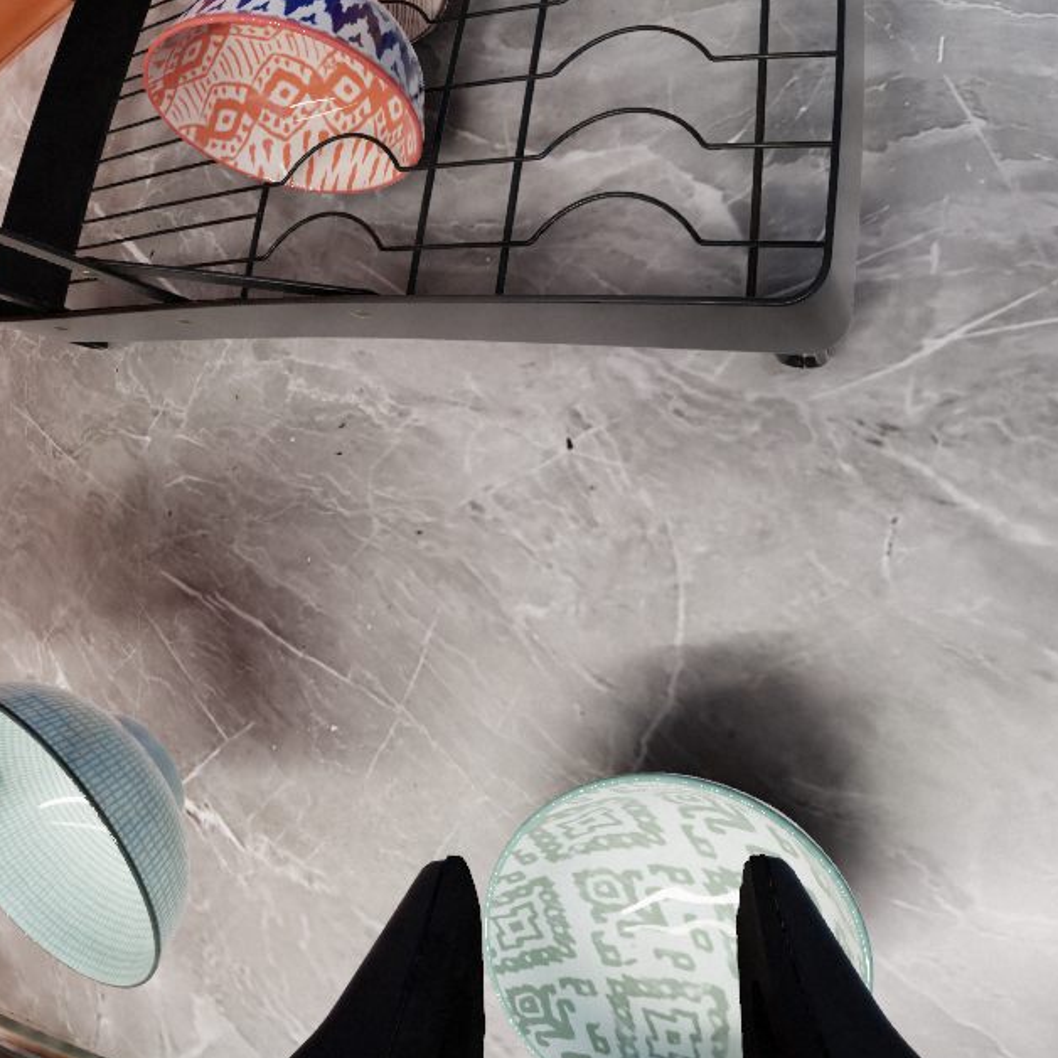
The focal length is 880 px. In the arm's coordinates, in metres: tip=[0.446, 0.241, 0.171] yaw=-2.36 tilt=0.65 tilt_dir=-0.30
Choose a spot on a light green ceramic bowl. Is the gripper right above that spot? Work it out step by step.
Light green ceramic bowl: pixel (66, 769)
Where the gripper would land: (818, 694)
Offset right in the image ≈ -0.181 m
Offset up in the image ≈ -0.018 m
Image right, in the arm's axes = (cos(yaw), sin(yaw)) = (cos(-2.36), sin(-2.36)) = (-0.710, -0.704)
Image up, in the arm's axes = (-sin(yaw), cos(yaw)) = (0.704, -0.710)
Move = offset right × image right + offset up × image up = -0.181 × (-0.710, -0.704) + (-0.018) × (0.704, -0.710) = (0.116, 0.140) m
Target = tip + move = (0.446, 0.241) + (0.116, 0.140) = (0.562, 0.381) m
Length of the move = √(0.116² + 0.140²) = 0.182 m
Lined up (within 0.02 m)? 0.182 ≥ 0.02, so no
